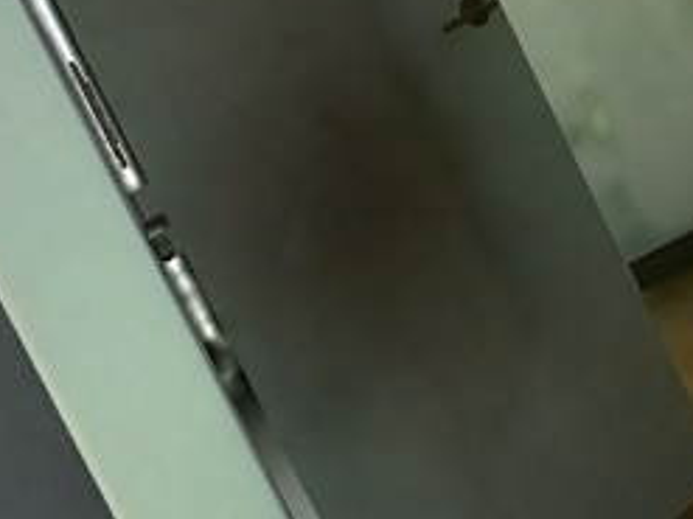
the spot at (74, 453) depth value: 2.82 m
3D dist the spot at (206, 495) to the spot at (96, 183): 0.29 m
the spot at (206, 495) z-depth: 2.20 m
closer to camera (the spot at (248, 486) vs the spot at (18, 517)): the spot at (248, 486)
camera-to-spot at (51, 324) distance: 2.17 m
